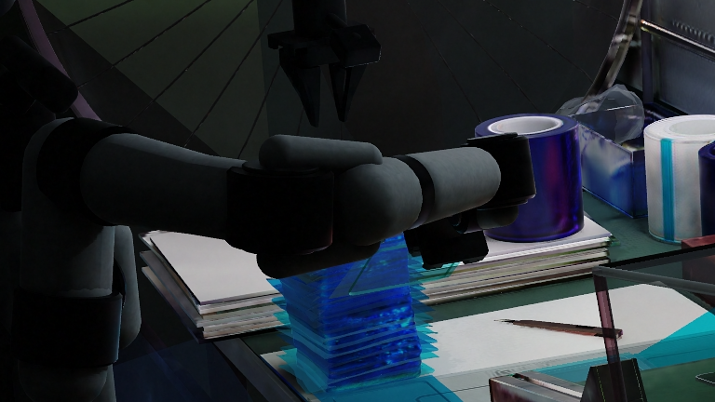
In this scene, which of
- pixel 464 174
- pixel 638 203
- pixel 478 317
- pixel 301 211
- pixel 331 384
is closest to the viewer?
pixel 301 211

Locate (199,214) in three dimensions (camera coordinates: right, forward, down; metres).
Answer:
(-0.130, 2.241, 0.011)

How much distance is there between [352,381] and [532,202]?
42.9cm

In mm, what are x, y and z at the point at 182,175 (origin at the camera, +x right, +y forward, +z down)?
(-145, 2254, -21)

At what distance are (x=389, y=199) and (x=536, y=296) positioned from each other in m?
0.962

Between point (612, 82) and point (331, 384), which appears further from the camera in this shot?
point (612, 82)

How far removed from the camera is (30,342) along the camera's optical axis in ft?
7.820

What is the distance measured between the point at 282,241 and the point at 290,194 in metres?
0.039

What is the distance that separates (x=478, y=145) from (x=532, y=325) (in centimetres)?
66.8

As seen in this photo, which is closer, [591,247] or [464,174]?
[464,174]

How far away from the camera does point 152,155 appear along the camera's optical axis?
2.287 metres

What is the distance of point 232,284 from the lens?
316.4cm

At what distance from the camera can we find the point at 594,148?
11.596 feet

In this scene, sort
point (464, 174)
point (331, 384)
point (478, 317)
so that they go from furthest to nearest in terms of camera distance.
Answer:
1. point (478, 317)
2. point (331, 384)
3. point (464, 174)

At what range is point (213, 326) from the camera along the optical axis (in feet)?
10.196

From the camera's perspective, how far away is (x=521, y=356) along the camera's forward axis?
116.56 inches

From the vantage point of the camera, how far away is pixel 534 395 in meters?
2.171

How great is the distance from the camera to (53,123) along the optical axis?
2.398m

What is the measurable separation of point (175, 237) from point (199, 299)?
0.263m

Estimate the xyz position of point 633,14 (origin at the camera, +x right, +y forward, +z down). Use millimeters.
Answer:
(366, 3616, -247)

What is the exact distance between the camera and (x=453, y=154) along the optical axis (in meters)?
2.361

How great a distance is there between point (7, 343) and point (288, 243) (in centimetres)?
42.2

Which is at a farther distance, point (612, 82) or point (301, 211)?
point (612, 82)
